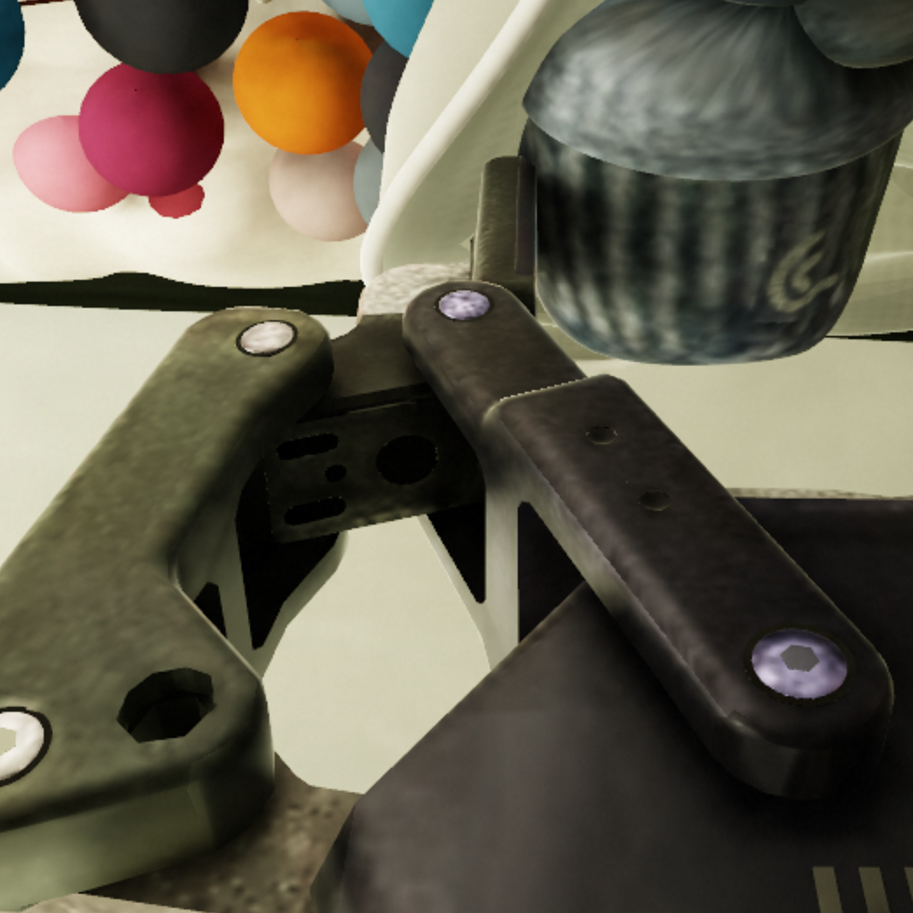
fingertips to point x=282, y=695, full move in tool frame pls left by 10.5 cm, down by 17.5 cm, forward by 7.6 cm
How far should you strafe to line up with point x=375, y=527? left by 8.4 cm
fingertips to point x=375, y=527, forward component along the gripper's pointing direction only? around 11.3 cm
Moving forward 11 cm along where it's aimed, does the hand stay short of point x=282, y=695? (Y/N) N
